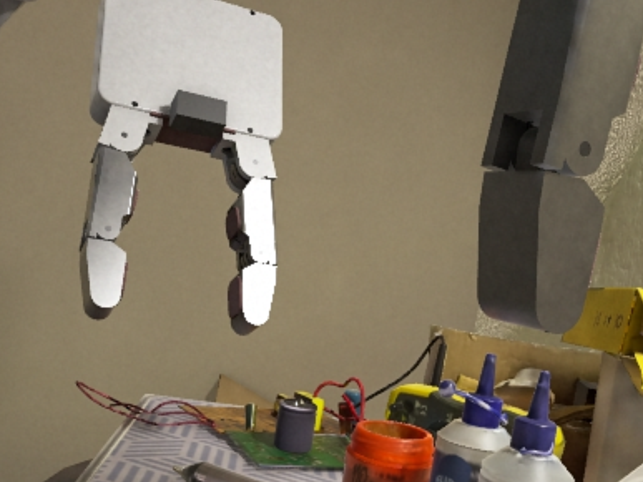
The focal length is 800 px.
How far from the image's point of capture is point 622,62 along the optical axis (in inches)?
10.38

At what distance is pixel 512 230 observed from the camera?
0.879ft

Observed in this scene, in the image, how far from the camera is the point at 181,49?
0.69 m

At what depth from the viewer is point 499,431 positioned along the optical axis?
482 mm

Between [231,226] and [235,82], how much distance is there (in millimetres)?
127

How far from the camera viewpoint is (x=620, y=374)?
62.1 cm

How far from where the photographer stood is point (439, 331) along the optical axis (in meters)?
0.83

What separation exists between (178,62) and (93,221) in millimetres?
163

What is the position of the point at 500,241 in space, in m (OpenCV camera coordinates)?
(0.062, 0.000, 0.274)

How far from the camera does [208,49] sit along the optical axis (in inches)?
27.72

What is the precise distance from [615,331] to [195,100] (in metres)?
0.38

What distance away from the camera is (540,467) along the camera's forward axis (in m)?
0.42

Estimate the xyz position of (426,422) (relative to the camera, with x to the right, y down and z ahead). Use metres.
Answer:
(0.087, 0.152, 0.656)

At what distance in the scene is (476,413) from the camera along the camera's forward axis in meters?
0.48

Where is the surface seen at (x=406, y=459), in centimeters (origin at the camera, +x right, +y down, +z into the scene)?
(5.7, 14.8, 53.2)
